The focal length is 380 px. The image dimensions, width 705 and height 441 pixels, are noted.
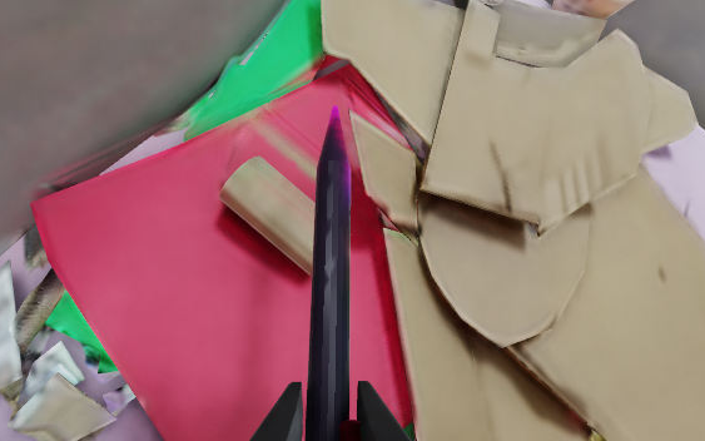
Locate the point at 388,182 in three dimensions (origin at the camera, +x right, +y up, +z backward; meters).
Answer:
(0.024, 0.025, -0.256)

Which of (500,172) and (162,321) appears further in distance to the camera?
(500,172)

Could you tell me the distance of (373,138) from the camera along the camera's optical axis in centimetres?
26.3

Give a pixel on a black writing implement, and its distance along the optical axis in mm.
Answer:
(336,239), 110 mm

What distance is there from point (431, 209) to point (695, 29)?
0.41 metres

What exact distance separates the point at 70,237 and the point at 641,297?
404 mm

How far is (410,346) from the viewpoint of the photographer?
224 millimetres

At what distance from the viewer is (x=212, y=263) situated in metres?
0.21

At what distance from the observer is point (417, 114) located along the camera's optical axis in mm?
276

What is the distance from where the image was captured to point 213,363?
0.652ft

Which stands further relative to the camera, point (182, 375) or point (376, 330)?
point (376, 330)

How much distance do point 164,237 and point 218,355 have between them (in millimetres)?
71

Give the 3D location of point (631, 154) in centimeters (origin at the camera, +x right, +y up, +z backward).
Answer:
(25.3, 5.9, -35.7)

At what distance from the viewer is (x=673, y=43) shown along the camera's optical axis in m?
0.46

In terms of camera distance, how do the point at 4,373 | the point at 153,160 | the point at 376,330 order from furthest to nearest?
the point at 376,330
the point at 153,160
the point at 4,373

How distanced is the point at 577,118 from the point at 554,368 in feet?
0.68

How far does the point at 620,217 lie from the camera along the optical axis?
0.34 m

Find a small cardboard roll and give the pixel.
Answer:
(251, 184)

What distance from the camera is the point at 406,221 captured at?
254 mm
